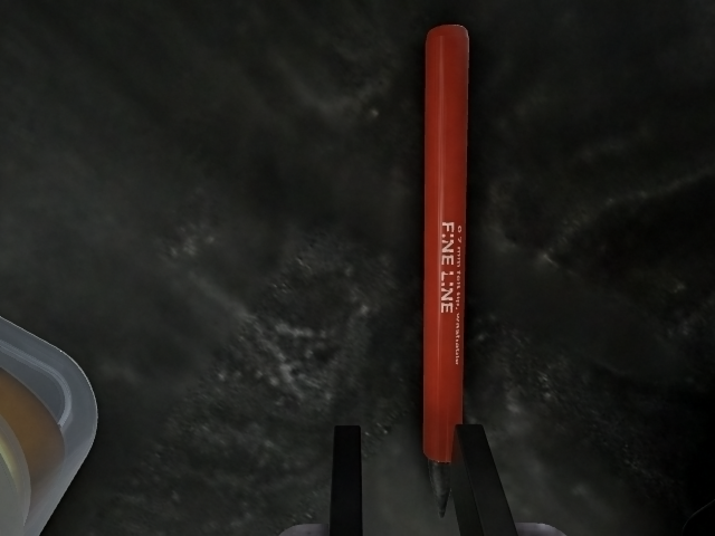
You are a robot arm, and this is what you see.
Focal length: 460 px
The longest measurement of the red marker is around fifteen centimetres.
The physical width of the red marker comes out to one centimetre.
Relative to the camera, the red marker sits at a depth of twelve centimetres.
